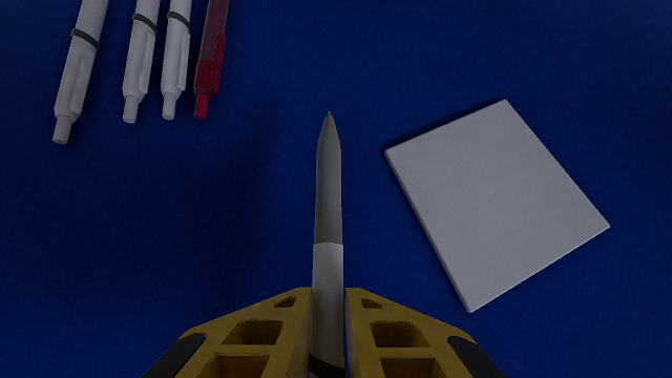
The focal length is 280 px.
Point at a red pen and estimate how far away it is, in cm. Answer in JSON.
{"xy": [203, 88], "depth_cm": 14.0}
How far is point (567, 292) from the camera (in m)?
0.13
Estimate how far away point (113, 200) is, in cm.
13.0
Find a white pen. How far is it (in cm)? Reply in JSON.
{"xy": [96, 14], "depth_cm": 15.2}
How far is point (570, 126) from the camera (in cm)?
15.3
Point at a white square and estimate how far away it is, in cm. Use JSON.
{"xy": [479, 228], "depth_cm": 12.9}
